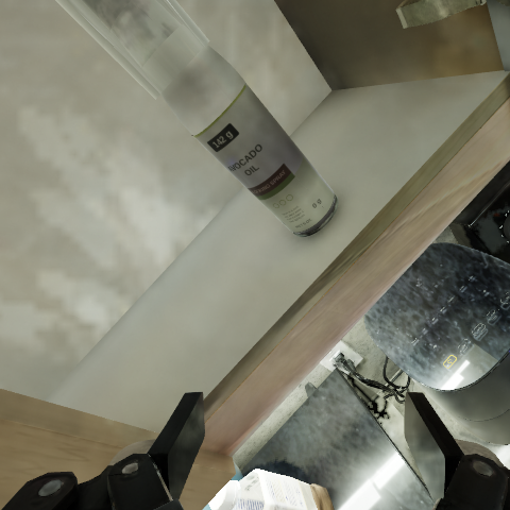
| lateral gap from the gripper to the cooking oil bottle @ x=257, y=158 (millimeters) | left by 32 |
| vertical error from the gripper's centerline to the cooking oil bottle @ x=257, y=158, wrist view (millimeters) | up by 126 |
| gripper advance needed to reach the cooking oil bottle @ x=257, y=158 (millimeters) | 91 |
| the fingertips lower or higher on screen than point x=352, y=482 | higher |
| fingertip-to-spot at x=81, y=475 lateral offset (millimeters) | left by 142 |
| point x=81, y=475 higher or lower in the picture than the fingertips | lower |
